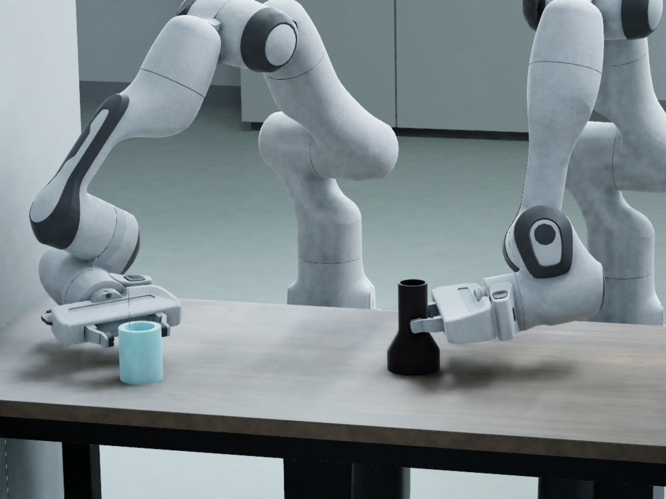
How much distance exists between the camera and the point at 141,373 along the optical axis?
363.2 centimetres

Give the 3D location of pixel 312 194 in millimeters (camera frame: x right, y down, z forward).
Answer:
(-35, -92, 4149)

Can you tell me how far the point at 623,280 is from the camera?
13.195ft

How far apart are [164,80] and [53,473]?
807mm

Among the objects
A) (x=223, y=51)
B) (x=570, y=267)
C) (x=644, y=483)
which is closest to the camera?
(x=644, y=483)

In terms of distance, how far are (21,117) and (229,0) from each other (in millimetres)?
406

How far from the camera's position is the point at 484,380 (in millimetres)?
3628

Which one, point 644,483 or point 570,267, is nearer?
point 644,483

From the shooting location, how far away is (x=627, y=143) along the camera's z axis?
3951 mm

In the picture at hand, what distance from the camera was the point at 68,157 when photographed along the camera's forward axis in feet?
12.431

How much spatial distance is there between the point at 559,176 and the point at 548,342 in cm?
26.0

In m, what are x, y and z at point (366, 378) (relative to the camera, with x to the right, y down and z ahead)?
(0.050, 0.192, 3.644)

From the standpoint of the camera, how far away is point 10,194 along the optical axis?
3.985 metres

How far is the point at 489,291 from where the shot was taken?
3633mm

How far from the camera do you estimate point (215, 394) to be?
358.2 centimetres

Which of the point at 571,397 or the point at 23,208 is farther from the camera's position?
the point at 23,208

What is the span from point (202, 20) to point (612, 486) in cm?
104.1
